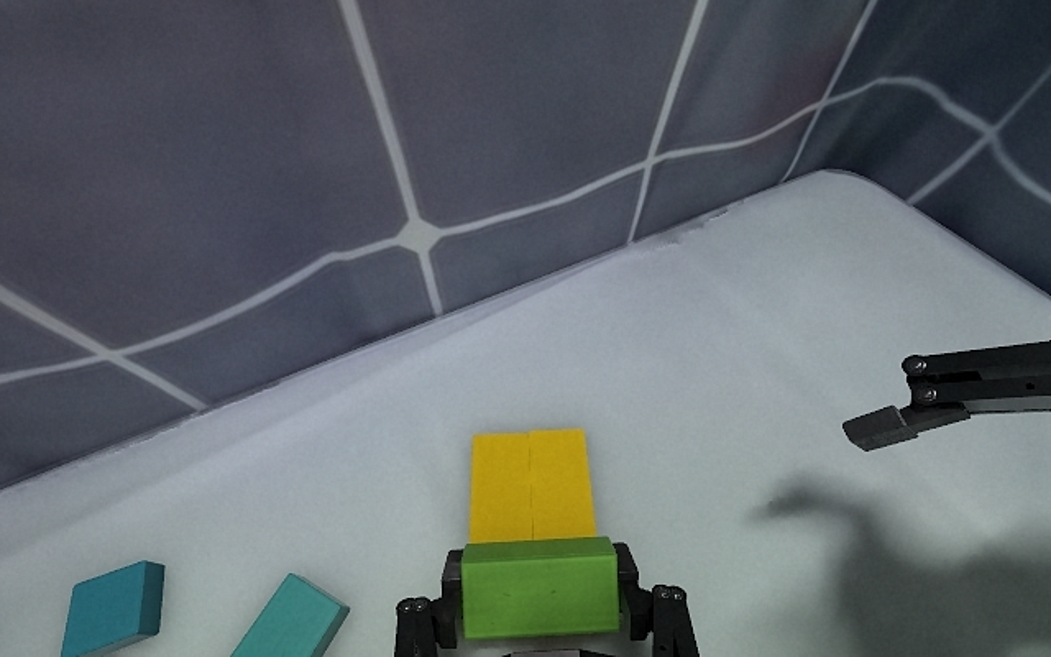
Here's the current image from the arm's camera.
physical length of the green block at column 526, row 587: 6 cm
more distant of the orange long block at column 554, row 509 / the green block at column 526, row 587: the orange long block
